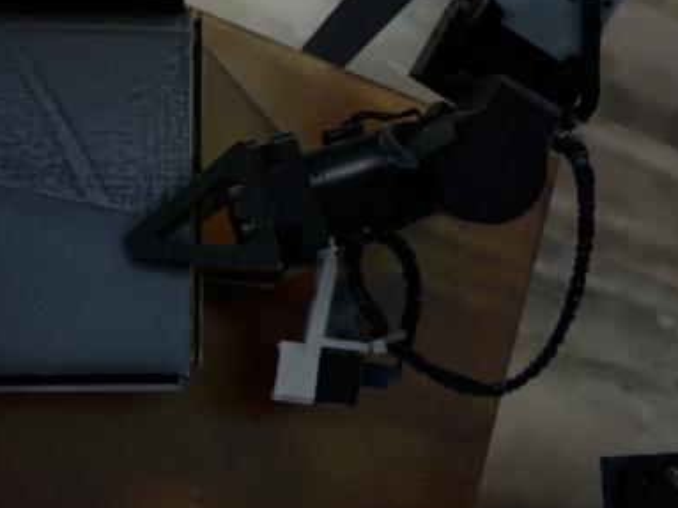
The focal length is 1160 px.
distance camera the spot at pixel (18,404)
A) 4.4 inches B) 14.6 inches C) 26.6 inches D) 8.0 inches
C

Looking at this photo, what's the depth of the spot at pixel (32,376)?
A) 22.8 inches B) 48.8 inches
A

How far apart are the spot at pixel (314,15) and the spot at pixel (551,438) in real space, point to point?
A) 234.1 inches B) 112.6 inches C) 26.0 inches D) 54.1 inches
C

Looking at this photo, what's the depth of the spot at pixel (551,438)?
A) 62.4 inches B) 29.3 inches
A

